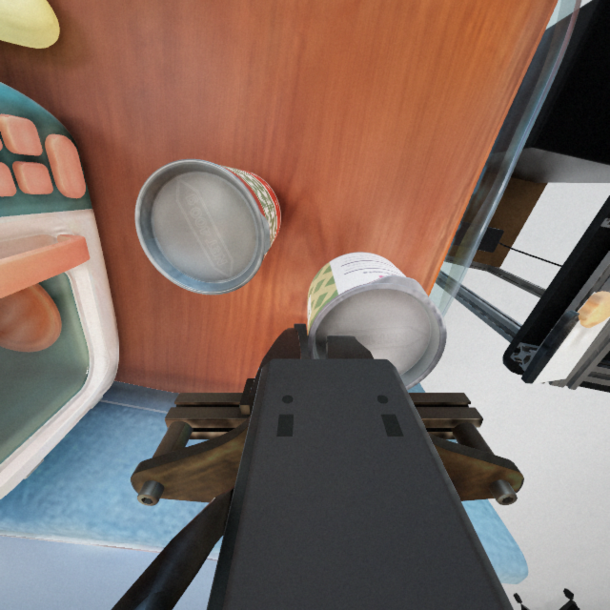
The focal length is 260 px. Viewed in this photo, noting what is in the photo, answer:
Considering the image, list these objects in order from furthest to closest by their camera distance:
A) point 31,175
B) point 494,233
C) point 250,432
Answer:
point 494,233 → point 31,175 → point 250,432

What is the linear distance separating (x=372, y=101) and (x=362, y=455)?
208mm

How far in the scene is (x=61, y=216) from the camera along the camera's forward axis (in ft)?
0.570

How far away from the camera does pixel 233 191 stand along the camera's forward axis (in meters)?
0.125

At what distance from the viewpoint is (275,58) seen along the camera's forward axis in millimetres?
163

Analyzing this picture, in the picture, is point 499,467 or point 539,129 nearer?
point 499,467

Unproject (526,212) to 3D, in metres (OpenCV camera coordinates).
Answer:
(0.582, -0.244, 0.685)

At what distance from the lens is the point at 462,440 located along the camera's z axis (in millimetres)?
78

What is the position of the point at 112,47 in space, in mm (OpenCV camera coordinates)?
(-119, -159, 161)

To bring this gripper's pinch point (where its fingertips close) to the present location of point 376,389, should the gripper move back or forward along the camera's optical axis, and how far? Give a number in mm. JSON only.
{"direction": "back", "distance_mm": 81}

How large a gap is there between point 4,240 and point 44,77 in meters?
0.112

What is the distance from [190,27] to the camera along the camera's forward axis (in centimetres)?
15.7

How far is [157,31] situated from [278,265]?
16.0cm

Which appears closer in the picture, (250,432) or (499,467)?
(250,432)

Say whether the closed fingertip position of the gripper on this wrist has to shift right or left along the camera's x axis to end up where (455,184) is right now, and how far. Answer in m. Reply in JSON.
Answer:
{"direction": "right", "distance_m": 0.105}

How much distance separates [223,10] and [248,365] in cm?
26.0

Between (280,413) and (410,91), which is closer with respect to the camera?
(280,413)

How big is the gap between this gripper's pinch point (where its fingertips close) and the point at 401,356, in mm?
46

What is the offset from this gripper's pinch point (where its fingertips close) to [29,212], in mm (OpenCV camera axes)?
(-167, -73, 25)

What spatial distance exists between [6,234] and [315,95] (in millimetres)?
201

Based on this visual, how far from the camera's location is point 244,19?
0.155 metres

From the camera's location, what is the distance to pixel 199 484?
0.221 feet

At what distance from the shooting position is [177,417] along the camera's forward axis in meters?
0.081

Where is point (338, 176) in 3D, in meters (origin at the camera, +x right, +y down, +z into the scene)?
(0.025, -0.094, 0.190)

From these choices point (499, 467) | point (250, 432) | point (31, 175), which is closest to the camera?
point (250, 432)

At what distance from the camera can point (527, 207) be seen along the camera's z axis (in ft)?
2.230

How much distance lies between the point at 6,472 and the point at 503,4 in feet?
1.339
